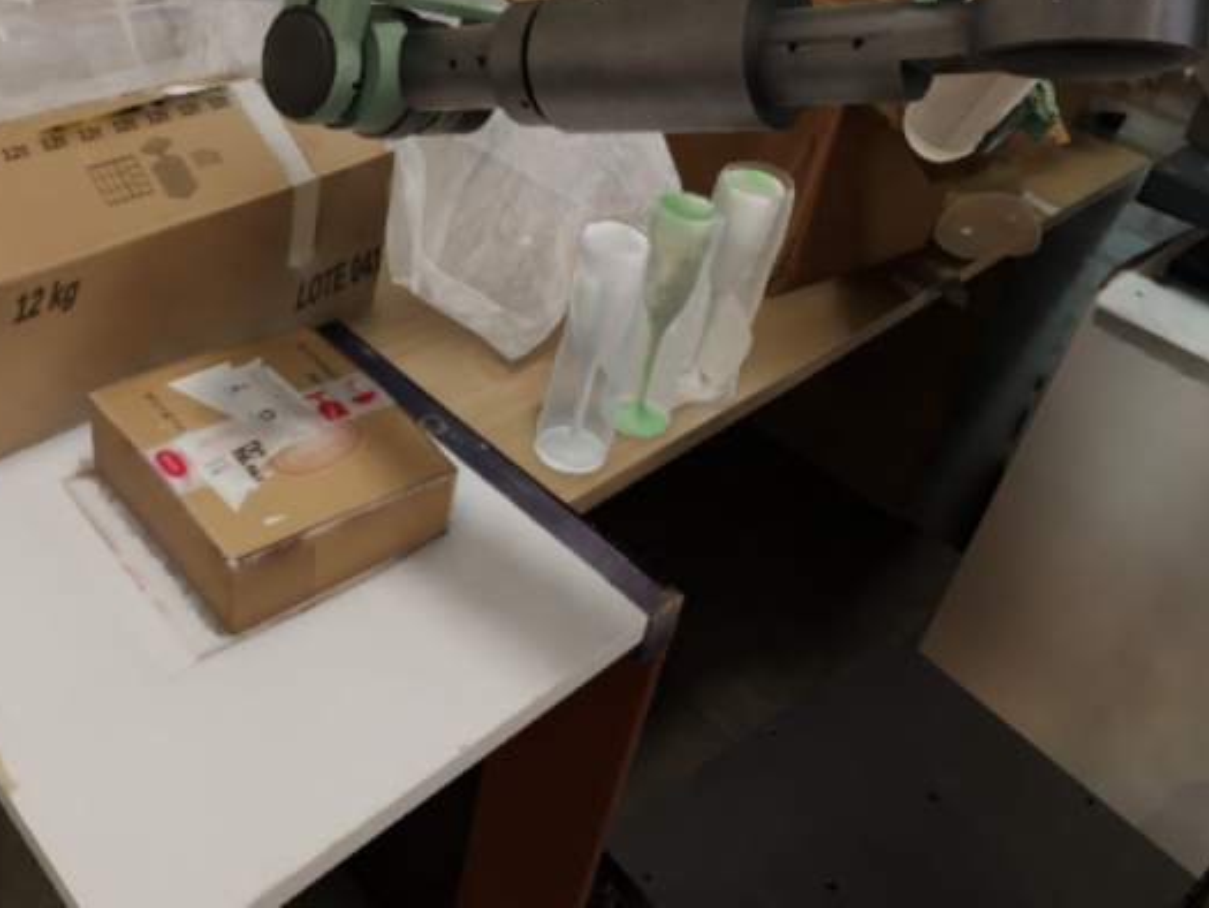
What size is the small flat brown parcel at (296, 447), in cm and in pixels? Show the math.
True size ~ 20.0 cm
Edge pixels: (141, 525), (393, 399)
Size in the image = sqrt((393 - 141)**2 + (525 - 399)**2) = 282 px
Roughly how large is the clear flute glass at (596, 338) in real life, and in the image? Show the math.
True size ~ 21.8 cm
Edge pixels: (566, 472), (623, 219)
Size in the image = sqrt((623 - 566)**2 + (472 - 219)**2) = 259 px
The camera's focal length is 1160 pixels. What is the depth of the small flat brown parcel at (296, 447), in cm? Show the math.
Distance from the camera = focal length * true size / size in the image = 1160 * 20.0 / 282 = 82.3 cm
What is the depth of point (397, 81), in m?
0.645
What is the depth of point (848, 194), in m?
1.206
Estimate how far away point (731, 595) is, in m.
2.024
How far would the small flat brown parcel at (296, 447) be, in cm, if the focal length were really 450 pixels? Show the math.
Distance from the camera = focal length * true size / size in the image = 450 * 20.0 / 282 = 31.9 cm
